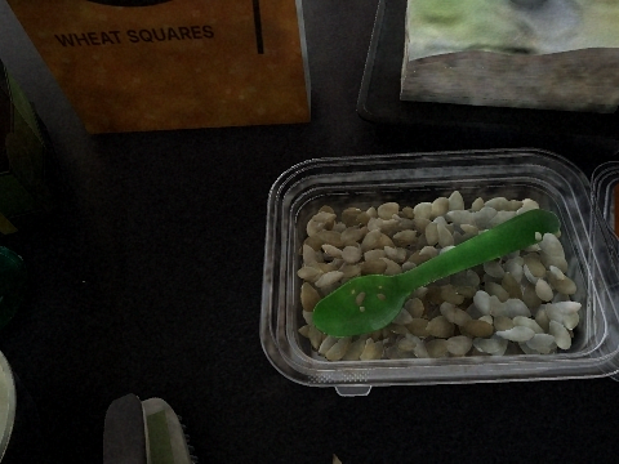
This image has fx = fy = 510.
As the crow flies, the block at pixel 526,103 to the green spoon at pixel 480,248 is 149 millimeters.
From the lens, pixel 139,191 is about 404 millimeters away.
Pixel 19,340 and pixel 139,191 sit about 133 millimeters from each other.
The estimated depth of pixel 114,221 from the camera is 390 millimeters.
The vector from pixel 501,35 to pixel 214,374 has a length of 292 millimeters.
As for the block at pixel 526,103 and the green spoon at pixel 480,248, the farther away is the block.
